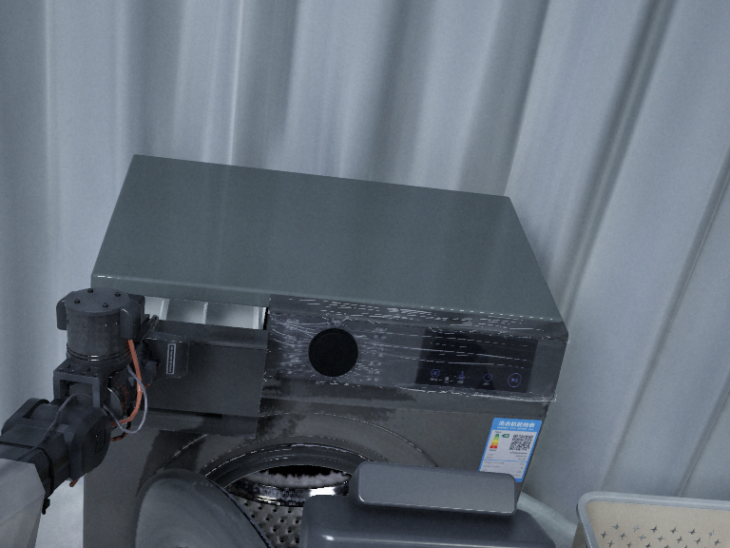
How far is the surface at <702, 68> from where the picture was taken (metres)? Use a full sentence.
=> The camera sees the surface at <702, 68> at a depth of 1.61 meters.
Estimate the real-world distance between the surface at <124, 311> and the surface at <246, 471>. (Unit: metres) Use a full sentence.
=> A straight line from the surface at <124, 311> to the surface at <246, 471> would be 0.47 meters long.
Depth of the surface at <190, 235> from the viewer (metres)? Use a full sentence.
=> Seen from the camera, the surface at <190, 235> lies at a depth of 1.27 meters.
Is the surface at <404, 452> further back in the scene than the surface at <597, 141>? Answer yes or no.
=> No.
What is the distance between the camera and the surface at <662, 164> (metres)? Use a full sentence.
=> The surface at <662, 164> appears at a camera distance of 1.71 meters.
quick q: the surface at <124, 311> under 0.48 meters from the cam? Answer yes or no.
=> No.
Distance from camera to the surface at <246, 471>: does it exceed 0.79 meters? Answer yes or no.
=> Yes.
what is distance between the surface at <190, 235> and the surface at <597, 141>
(Unit: metres) Use a full sentence.
=> The Euclidean distance from the surface at <190, 235> to the surface at <597, 141> measures 0.74 meters.
